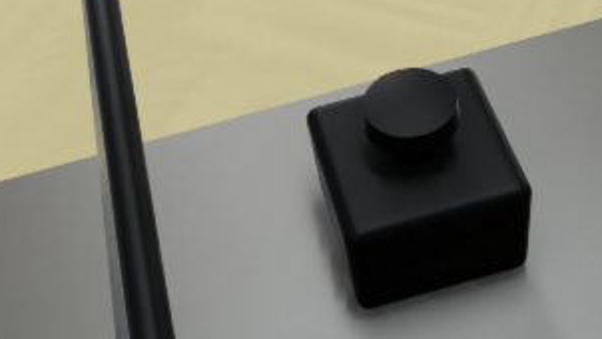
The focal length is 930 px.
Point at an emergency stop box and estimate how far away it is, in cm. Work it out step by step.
Location: (469, 202)
Edge pixels: (390, 71), (456, 284)
Span in the image = sqrt((456 - 390)^2 + (284 - 71)^2) = 223 px
True span: about 9.8 cm
Distance = focal length * true span / span in the image = 930 * 9.8 / 223 = 40.9 cm
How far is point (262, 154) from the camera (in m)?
0.478
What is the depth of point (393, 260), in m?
0.386
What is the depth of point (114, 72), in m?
0.176
